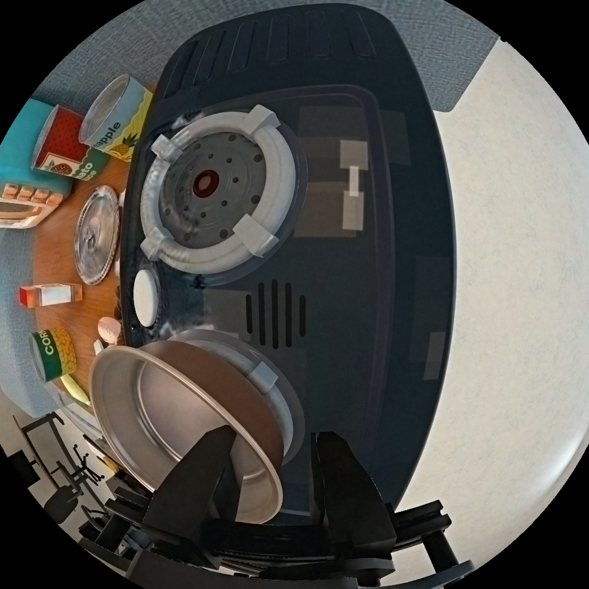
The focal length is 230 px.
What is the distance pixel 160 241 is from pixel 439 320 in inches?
4.85

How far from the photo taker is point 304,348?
0.09 meters

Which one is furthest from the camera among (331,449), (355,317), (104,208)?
(104,208)

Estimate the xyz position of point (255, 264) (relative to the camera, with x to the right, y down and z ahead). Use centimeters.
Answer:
(-1.6, -1.2, 9.0)

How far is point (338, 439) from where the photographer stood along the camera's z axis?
6.8cm

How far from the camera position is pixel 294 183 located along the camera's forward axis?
82 millimetres

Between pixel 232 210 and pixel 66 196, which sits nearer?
pixel 232 210

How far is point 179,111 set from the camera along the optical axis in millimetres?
89

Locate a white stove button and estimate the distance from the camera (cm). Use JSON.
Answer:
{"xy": [147, 302], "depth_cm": 9.9}

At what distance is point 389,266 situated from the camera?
0.261 ft

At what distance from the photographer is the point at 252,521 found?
6.0 centimetres

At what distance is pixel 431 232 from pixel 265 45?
0.470ft

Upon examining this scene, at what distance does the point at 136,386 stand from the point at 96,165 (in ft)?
0.73

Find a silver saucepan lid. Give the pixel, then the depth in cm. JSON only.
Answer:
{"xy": [94, 262], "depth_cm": 16.1}

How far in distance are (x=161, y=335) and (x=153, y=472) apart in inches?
3.16

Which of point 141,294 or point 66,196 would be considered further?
point 66,196

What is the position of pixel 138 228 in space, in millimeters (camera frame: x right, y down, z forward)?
(-86, -37, 101)

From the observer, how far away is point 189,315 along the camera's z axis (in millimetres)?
99

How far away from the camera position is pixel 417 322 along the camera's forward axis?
0.260 ft
